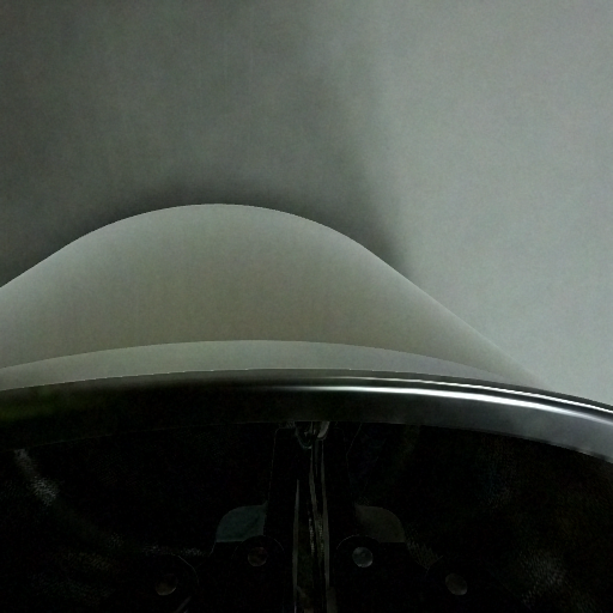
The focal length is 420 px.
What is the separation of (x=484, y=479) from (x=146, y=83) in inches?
5.85

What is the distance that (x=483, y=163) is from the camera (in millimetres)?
132

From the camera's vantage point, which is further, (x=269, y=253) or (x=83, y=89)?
(x=83, y=89)

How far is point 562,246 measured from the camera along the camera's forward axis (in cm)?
14.9

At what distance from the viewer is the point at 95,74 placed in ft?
0.345

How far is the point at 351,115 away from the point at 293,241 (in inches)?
2.34

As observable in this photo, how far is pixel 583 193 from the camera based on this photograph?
0.142 m

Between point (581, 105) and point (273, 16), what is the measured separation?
9.6 centimetres

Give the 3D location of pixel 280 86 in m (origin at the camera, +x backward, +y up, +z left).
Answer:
(-0.113, 0.059, 0.007)

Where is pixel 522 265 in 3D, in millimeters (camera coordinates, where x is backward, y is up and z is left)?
(-150, 15, -77)

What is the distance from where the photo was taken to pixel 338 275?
0.062 metres

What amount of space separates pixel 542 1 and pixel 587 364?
0.134 m

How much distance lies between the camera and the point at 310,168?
4.86 inches

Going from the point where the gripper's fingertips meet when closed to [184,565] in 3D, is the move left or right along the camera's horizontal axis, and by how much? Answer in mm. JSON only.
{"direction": "left", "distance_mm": 26}

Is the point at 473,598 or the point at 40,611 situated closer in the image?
the point at 473,598

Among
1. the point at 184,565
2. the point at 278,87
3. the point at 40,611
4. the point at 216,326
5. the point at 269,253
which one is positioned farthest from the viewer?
the point at 40,611

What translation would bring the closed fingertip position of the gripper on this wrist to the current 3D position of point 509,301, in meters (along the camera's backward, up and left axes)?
(-0.020, 0.048, -0.074)

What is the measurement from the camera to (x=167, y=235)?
77mm

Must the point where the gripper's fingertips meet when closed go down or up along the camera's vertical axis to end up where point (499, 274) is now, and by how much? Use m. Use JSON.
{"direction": "up", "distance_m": 0.058}

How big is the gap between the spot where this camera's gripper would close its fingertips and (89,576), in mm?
97

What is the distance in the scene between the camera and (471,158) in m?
0.130

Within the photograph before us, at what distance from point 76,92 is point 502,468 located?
153mm

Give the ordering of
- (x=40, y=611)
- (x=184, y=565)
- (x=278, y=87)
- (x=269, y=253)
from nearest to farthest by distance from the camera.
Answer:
(x=269, y=253) → (x=184, y=565) → (x=278, y=87) → (x=40, y=611)

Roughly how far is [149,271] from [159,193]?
0.072 metres

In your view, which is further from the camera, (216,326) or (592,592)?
(592,592)

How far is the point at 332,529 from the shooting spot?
3.87 inches

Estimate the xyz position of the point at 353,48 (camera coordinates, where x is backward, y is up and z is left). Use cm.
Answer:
(-11.2, 6.9, -1.3)
